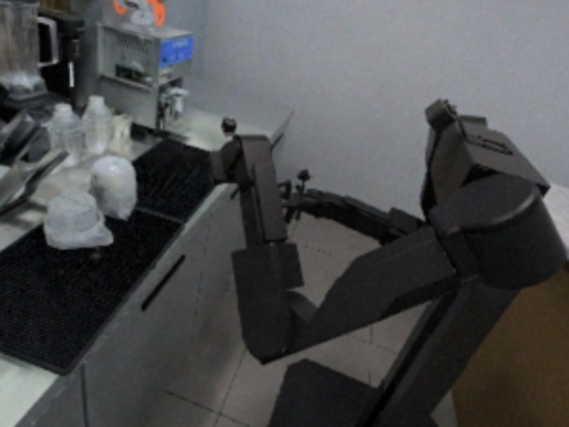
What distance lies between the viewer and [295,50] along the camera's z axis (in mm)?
2394

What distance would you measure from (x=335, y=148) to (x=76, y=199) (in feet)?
7.004

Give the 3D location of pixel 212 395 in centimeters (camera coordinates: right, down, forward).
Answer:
(-29.7, 74.1, 156.9)

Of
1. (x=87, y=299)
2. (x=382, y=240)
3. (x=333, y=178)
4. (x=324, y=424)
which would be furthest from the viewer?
(x=333, y=178)

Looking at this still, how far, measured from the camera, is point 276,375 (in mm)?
1706

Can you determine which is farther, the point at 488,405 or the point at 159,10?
the point at 488,405

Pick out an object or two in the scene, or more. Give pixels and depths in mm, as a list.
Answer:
- black rubber bar mat (82, 291): 746 mm
- dispenser rack (23, 129): 800 mm

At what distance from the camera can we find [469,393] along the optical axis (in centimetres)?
167.5

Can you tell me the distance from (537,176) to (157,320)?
3.190ft

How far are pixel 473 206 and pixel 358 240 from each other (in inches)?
88.63

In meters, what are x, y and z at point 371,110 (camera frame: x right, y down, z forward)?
(0.637, -0.765, 2.489)

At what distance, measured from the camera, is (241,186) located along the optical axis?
66.2 cm

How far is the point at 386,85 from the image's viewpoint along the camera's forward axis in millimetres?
2375

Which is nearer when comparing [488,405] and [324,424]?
[324,424]

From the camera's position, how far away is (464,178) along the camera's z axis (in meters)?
0.537

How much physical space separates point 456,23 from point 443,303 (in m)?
1.998

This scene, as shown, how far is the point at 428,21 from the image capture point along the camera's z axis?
2.111 meters

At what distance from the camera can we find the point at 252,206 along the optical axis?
617 millimetres
